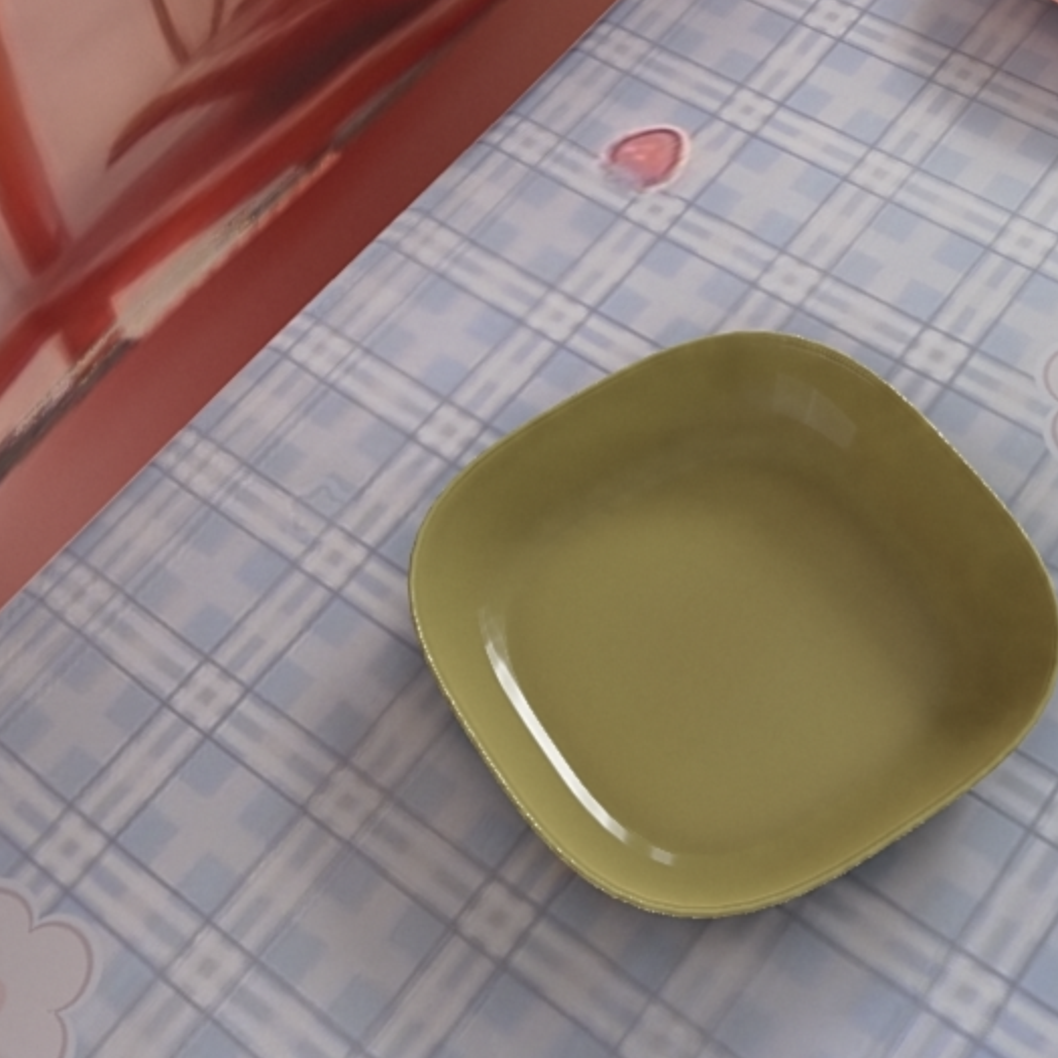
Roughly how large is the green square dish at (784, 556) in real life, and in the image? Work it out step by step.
Actual size ≈ 14.6 cm
Edges: (494, 775), (966, 460)
Size in pixels = √((966 − 494)² + (775 − 460)²) = 567 px
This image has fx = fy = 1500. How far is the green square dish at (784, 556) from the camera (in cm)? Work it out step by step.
Depth = focal length × actual size ÷ size in pixels = 1500 × 14.6 ÷ 567 = 38.6 cm
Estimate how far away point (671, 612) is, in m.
0.40
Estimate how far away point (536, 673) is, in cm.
39.7
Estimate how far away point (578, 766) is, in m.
0.38
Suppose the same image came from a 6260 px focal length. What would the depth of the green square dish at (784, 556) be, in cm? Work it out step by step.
Depth = focal length × actual size ÷ size in pixels = 6260 × 14.6 ÷ 567 = 161.2 cm
